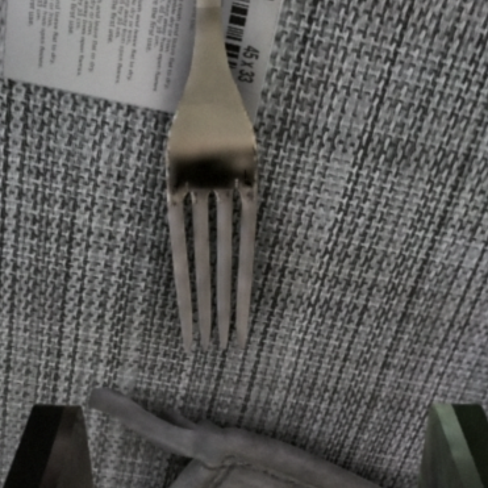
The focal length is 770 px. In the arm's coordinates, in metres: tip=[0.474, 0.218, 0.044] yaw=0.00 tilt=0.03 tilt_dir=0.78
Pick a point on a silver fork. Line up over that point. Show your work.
Silver fork: pixel (213, 150)
Going straight down, the gripper lands at: (242, 224)
Offset right in the picture ≈ -0.007 m
Offset up in the picture ≈ 0.018 m
Picture right, in the arm's axes = (cos(yaw), sin(yaw)) = (cos(0.00), sin(0.00)) = (1.000, 0.000)
Picture up, in the arm's axes = (-sin(yaw), cos(yaw)) = (0.000, 1.000)
Move = offset right · picture right + offset up · picture up = -0.007 · (1.000, 0.000) + 0.018 · (0.000, 1.000) = (-0.007, 0.018) m
Goal = tip + move = (0.474, 0.218) + (-0.007, 0.018) = (0.467, 0.236) m
Distance to move = √((-0.007)² + 0.018²) = 0.019 m
Already lined up (within 0.02 m)? 0.019 < 0.02, so yes
